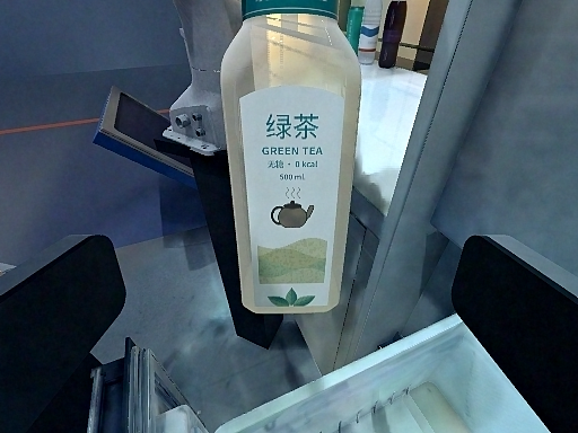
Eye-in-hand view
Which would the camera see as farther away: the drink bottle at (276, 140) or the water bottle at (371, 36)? The water bottle.
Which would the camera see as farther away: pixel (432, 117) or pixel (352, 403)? Pixel (352, 403).
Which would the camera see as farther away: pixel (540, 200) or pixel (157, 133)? Pixel (157, 133).
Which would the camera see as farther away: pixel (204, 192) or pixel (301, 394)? Pixel (204, 192).
